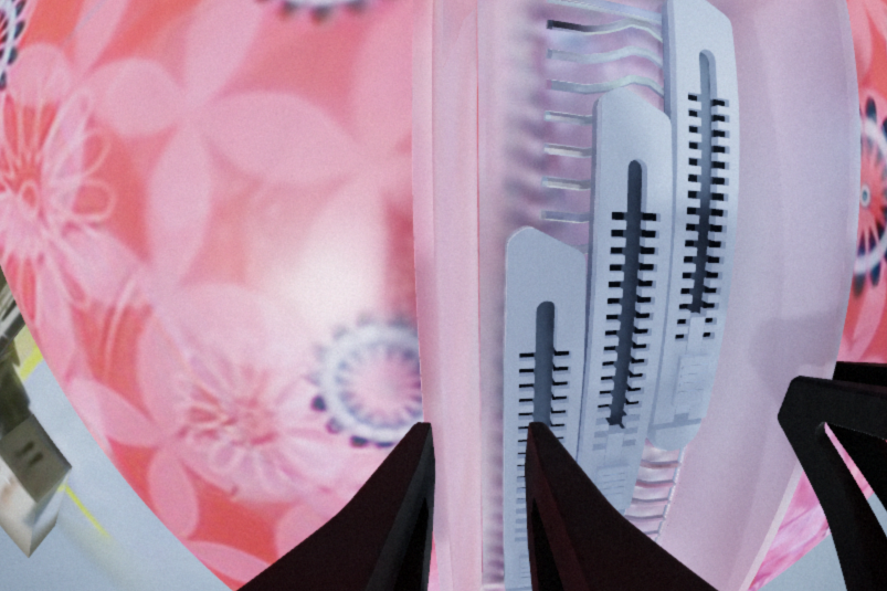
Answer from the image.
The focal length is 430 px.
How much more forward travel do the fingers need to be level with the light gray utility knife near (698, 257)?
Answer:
5.5 centimeters
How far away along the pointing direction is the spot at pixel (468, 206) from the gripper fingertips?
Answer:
5.1 centimeters
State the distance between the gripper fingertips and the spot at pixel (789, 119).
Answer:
12.6 centimeters
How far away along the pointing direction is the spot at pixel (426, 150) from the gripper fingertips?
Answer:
1.8 centimeters
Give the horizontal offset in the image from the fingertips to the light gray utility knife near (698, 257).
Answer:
right by 6.9 centimeters
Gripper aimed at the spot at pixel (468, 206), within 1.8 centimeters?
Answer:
nope
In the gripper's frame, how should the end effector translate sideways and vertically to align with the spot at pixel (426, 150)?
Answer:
left by 1.0 centimeters and up by 5.5 centimeters
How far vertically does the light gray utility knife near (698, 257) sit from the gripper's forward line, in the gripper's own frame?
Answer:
up by 1.9 centimeters
